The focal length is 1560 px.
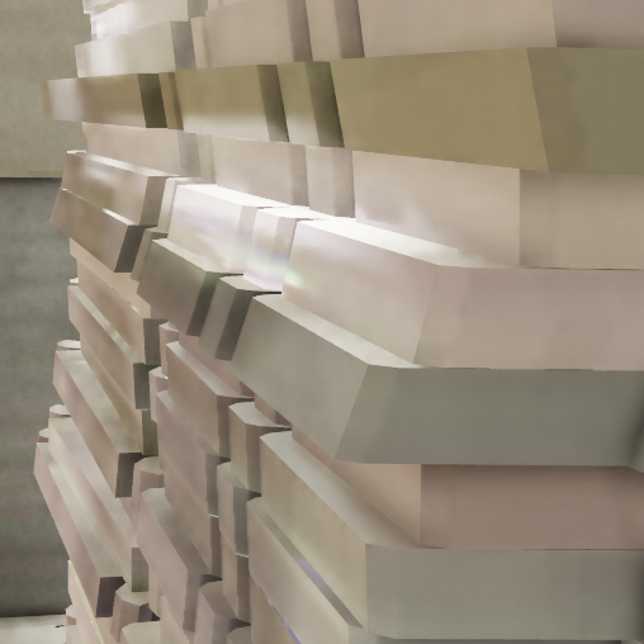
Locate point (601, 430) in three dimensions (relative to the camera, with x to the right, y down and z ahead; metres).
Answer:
(0.047, 0.018, 0.265)

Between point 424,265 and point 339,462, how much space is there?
0.07 metres

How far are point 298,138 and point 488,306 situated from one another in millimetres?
89

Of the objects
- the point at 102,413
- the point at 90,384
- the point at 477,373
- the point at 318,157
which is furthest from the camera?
the point at 90,384

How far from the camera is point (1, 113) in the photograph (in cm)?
114.4

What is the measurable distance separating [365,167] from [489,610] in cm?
9.9

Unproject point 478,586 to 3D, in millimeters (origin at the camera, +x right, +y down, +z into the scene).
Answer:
(28, 47, 277)

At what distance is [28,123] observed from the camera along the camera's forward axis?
115.0 cm

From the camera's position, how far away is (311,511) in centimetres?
31.6

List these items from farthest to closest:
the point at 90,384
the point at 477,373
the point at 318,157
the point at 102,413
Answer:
1. the point at 90,384
2. the point at 102,413
3. the point at 318,157
4. the point at 477,373

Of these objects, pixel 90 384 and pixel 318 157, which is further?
pixel 90 384

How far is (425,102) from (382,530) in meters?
0.08

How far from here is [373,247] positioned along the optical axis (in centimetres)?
28.8

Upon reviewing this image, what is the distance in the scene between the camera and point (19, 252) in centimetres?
117.8

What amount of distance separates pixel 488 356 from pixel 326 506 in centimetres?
6.0

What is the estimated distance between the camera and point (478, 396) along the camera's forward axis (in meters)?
0.26

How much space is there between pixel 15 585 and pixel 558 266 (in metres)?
1.02

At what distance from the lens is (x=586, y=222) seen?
25.2 cm

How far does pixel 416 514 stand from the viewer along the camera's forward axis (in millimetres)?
277

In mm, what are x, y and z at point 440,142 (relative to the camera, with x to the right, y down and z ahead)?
(19, -29, 254)

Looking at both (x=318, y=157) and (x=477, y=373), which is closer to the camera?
(x=477, y=373)

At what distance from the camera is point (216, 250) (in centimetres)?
41.3
